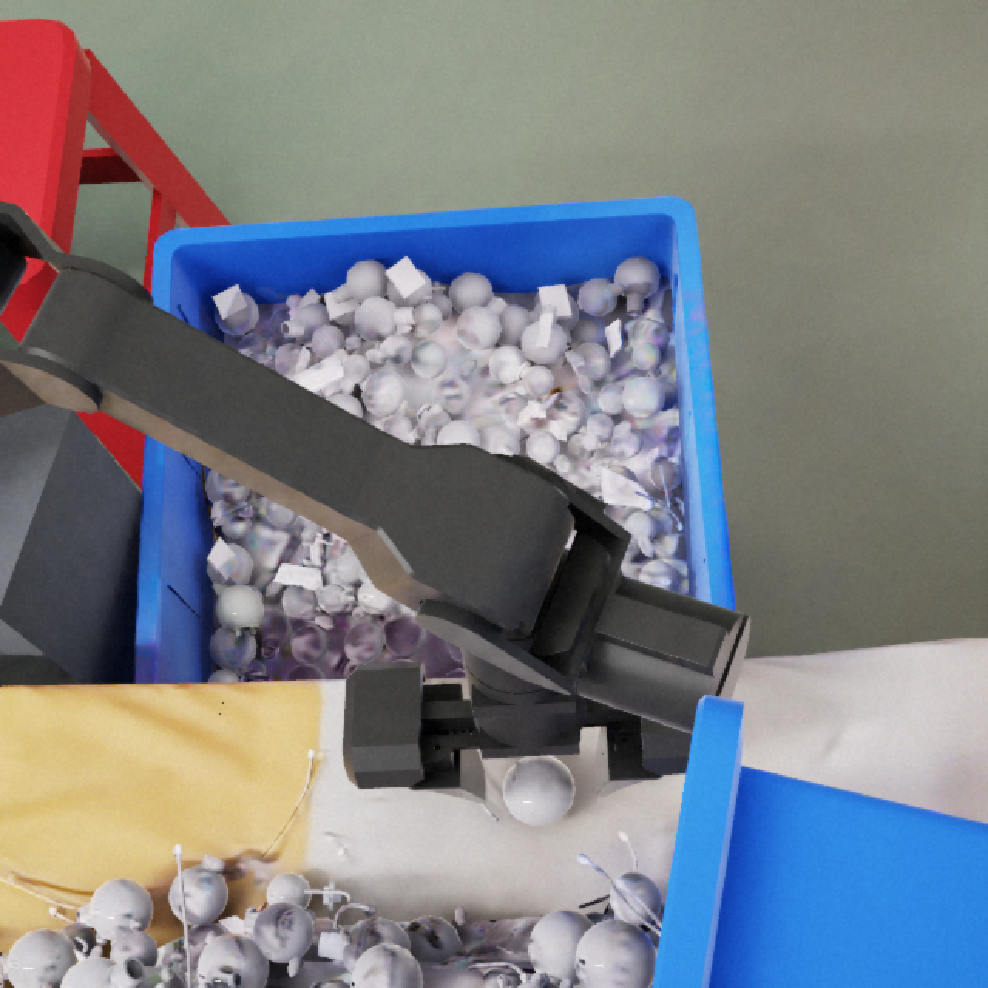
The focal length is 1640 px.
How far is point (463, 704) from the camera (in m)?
0.82
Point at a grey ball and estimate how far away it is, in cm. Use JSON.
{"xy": [550, 789], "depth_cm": 87.2}
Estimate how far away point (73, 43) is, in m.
1.47
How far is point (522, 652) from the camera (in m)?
0.67
